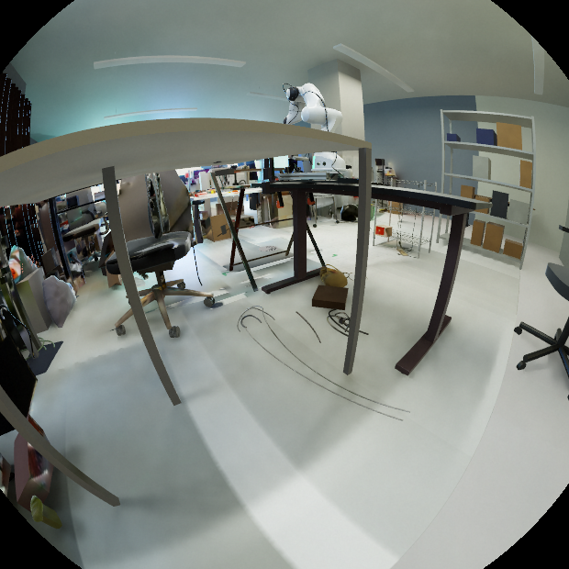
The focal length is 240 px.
* **lens-to-spot at pixel (379, 253) distance:** 7.6 feet
* **the spot at pixel (308, 267) camera distance:** 6.6 feet
* **closer to viewer the spot at pixel (259, 483) vs the spot at pixel (105, 295):** the spot at pixel (259, 483)
